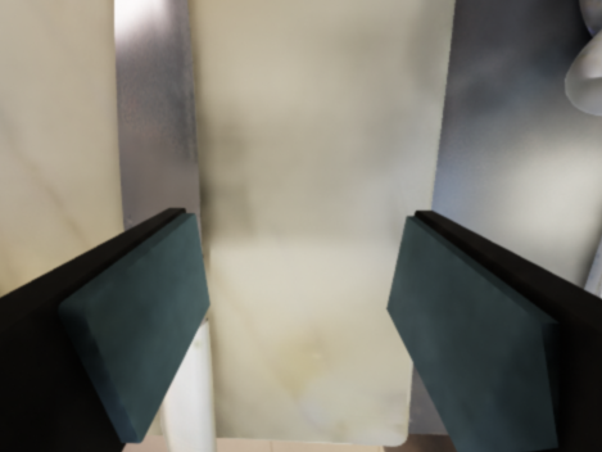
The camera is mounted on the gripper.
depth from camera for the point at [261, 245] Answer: 12.5 cm
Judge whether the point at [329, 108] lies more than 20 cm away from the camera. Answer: no
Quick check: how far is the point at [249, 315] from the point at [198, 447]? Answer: 8.4 cm
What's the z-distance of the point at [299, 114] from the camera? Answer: 11.5 cm
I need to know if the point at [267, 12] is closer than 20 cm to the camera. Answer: yes
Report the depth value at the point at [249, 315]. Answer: 13.2 cm
